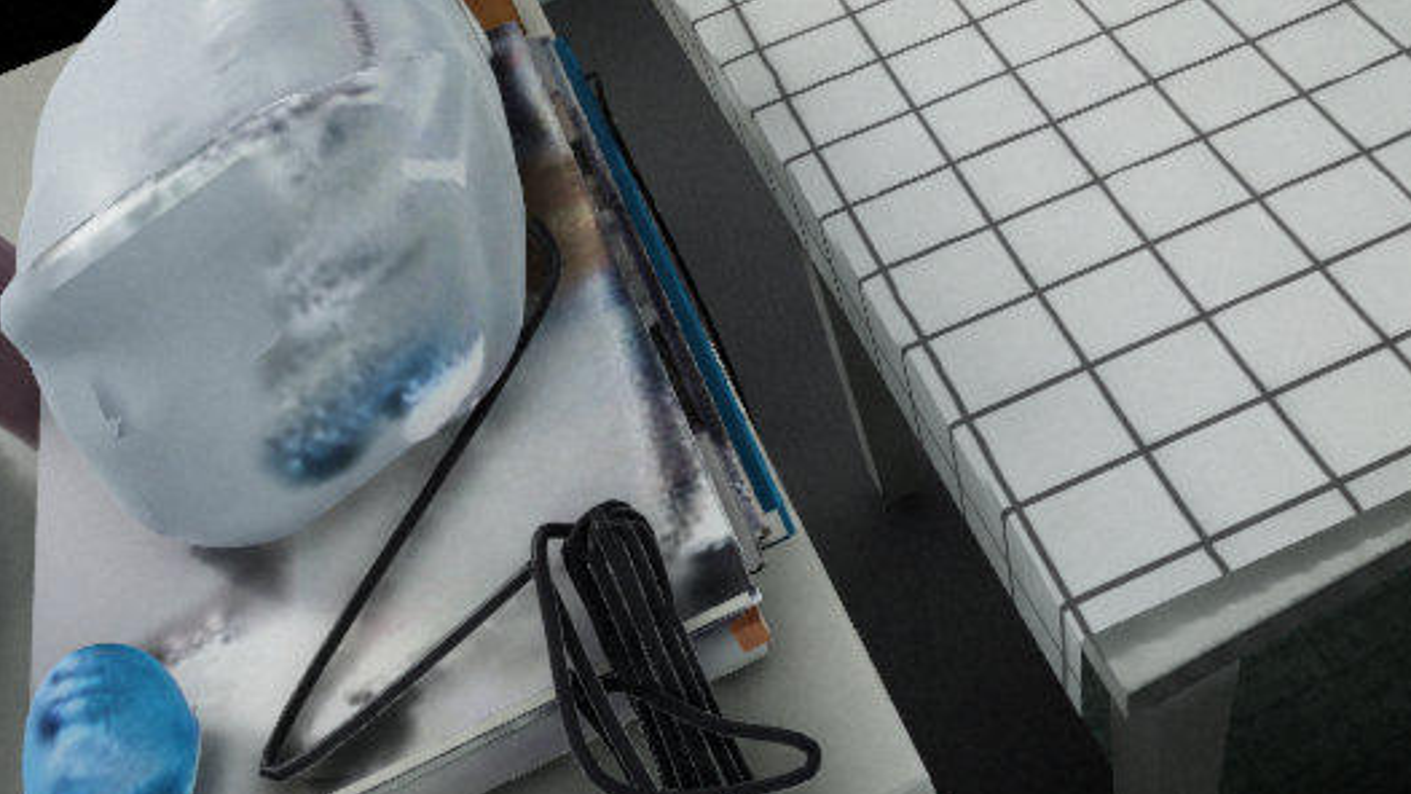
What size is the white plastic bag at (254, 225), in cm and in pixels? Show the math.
True span ~ 16.7 cm
Edge pixels: (37, 378), (490, 60)
Span in pixels = sqrt((490 - 37)**2 + (378 - 60)**2) = 553 px
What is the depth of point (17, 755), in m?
0.434
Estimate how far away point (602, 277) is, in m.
0.426
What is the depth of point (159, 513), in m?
0.355
